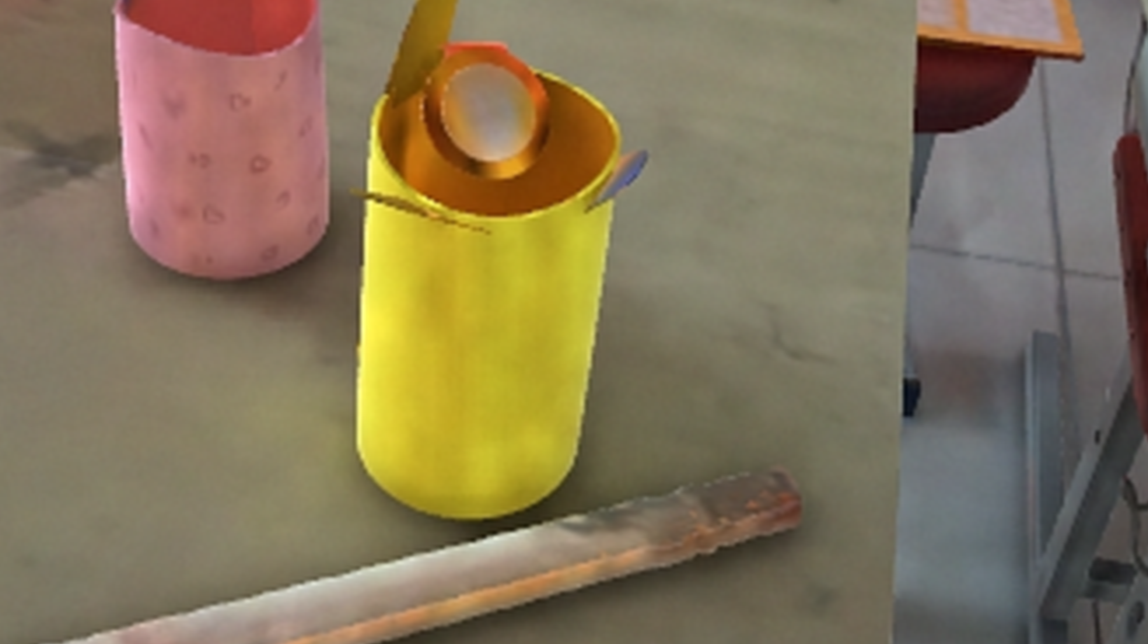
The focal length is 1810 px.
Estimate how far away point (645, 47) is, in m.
0.743
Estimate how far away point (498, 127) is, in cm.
49.9
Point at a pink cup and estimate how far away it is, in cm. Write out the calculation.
Location: (222, 138)
Opposite edges: (115, 43), (321, 30)
Size in the image = sqrt((321 - 115)^2 + (43 - 30)^2) = 206 px
Physical size ≈ 6.2 cm
Distance from the camera = focal length * physical size / size in the image = 1810 * 6.2 / 206 = 54.5 cm
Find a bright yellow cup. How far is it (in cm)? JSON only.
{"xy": [526, 257], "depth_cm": 47.0}
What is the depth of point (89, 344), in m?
0.572
